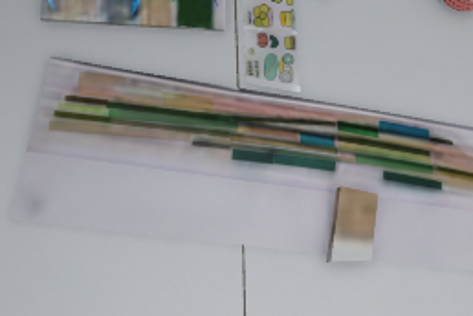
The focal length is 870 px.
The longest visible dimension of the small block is 9 centimeters.
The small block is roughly 5 centimeters across.
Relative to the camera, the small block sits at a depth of 101 centimeters.
